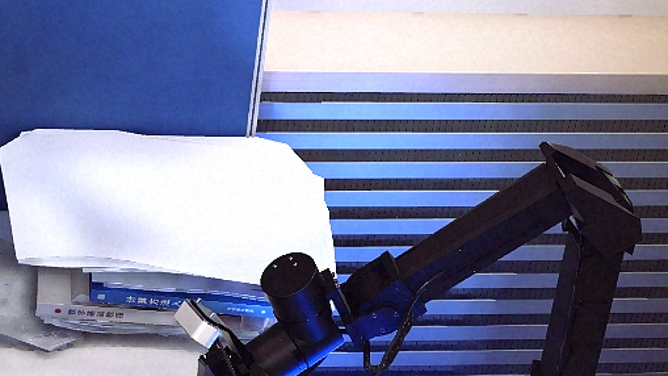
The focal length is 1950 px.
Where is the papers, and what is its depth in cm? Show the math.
Position in the image: (205, 196)
Edge pixels: (6, 200), (329, 213)
Apparent size = sqrt((329 - 6)**2 + (213 - 200)**2) = 323 px
Physical size ~ 39.8 cm
Distance = focal length * physical size / apparent size = 1950 * 39.8 / 323 = 240.3 cm
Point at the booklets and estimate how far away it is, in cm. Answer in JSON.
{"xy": [96, 325], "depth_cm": 235.1}
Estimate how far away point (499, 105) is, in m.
2.583
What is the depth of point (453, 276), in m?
2.003
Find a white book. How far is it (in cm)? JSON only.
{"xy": [51, 300], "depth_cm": 233.7}
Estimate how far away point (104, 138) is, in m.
2.483
